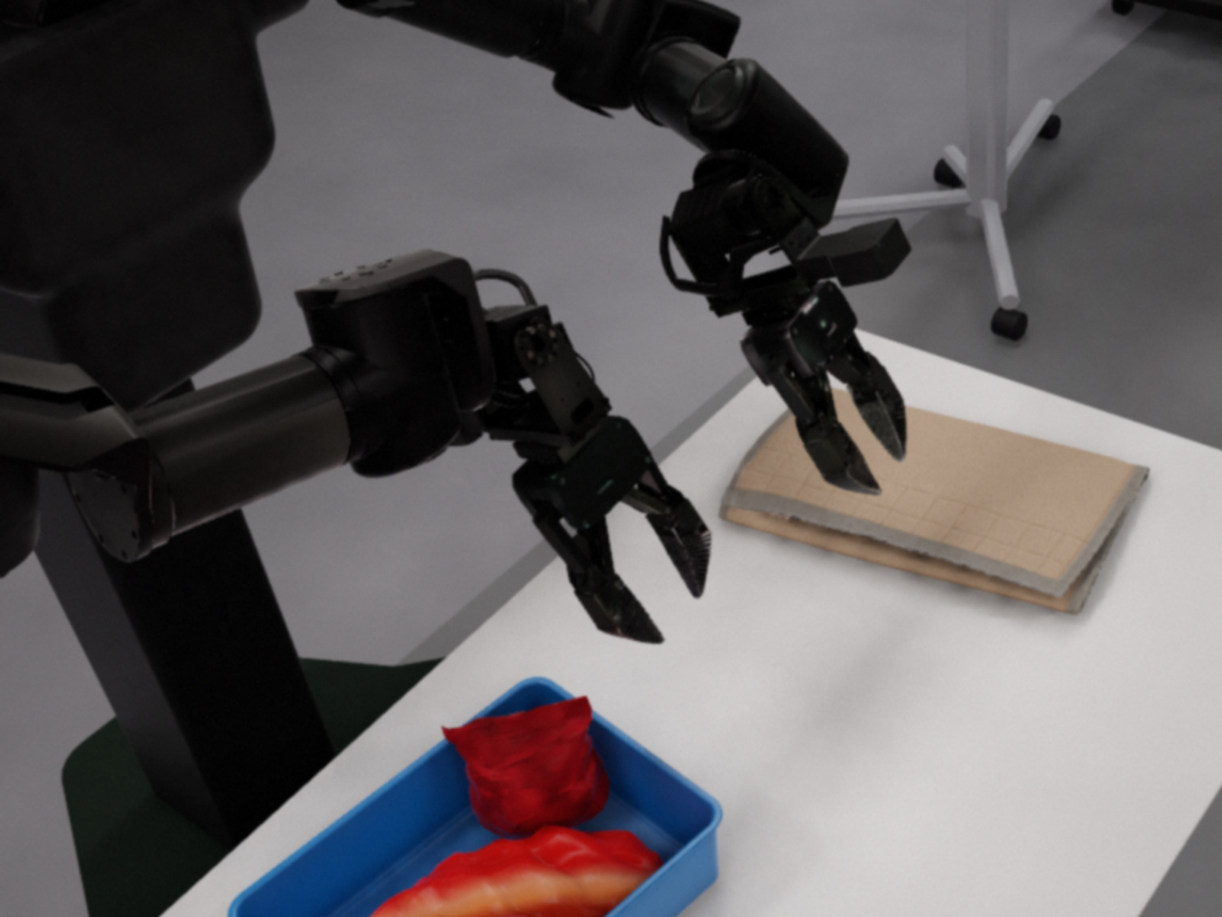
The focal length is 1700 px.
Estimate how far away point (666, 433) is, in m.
2.92
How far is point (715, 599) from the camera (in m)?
1.46
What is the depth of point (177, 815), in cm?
194.2
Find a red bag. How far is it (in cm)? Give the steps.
Position in the image: (510, 779)
Opposite edges: (469, 785), (598, 755)
Size in pixels = √((598 − 469)² + (785 − 755)²) = 132 px
Real size ≈ 9.8 cm
Distance = focal length × real size ÷ size in pixels = 1700 × 9.8 ÷ 132 = 126.2 cm
